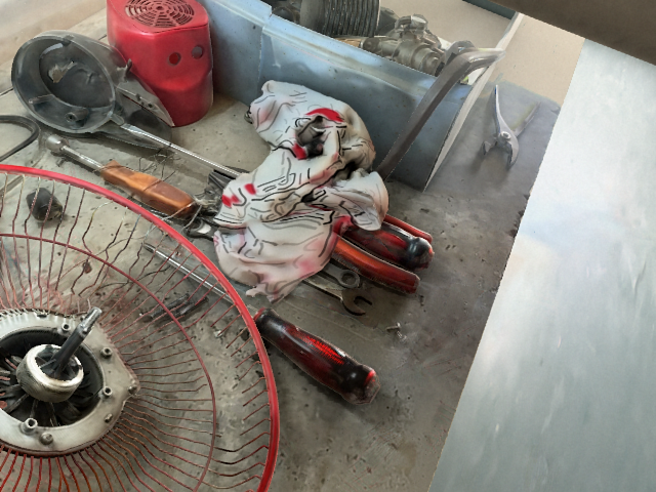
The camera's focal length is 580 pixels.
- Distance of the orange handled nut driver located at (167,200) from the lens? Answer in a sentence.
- The camera's distance to the orange handled nut driver located at (167,200) comes out to 50.3 centimetres.
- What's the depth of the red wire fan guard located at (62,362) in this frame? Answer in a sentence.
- Relative to the camera, the red wire fan guard located at (62,362) sits at a depth of 34.0 centimetres.
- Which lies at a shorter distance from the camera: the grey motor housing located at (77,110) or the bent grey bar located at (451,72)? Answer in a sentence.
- When the grey motor housing located at (77,110) and the bent grey bar located at (451,72) are compared by distance to the camera, the closer is the bent grey bar.
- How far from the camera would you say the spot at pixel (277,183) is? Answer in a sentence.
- The spot at pixel (277,183) is at a depth of 49.0 centimetres.
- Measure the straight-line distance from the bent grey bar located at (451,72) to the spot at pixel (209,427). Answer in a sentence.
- Measured point to point, the bent grey bar located at (451,72) and the spot at pixel (209,427) are 33.6 centimetres apart.
